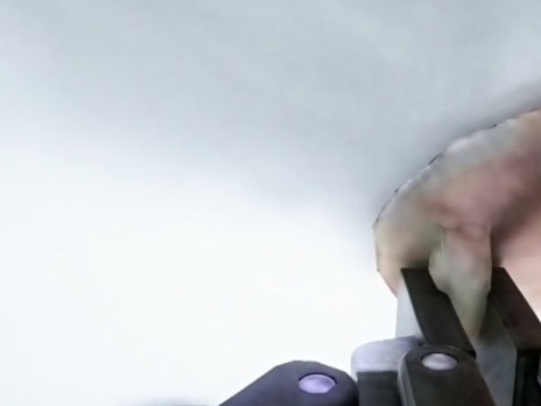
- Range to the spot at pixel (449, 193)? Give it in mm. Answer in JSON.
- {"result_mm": 146}
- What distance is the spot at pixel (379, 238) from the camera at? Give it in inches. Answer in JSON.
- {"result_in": 6.4}
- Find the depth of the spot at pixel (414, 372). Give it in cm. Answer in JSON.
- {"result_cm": 12.1}
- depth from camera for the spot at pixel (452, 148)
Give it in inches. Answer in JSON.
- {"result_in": 5.4}
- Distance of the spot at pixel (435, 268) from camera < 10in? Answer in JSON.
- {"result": true}
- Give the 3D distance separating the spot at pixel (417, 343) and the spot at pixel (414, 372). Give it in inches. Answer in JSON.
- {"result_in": 0.9}
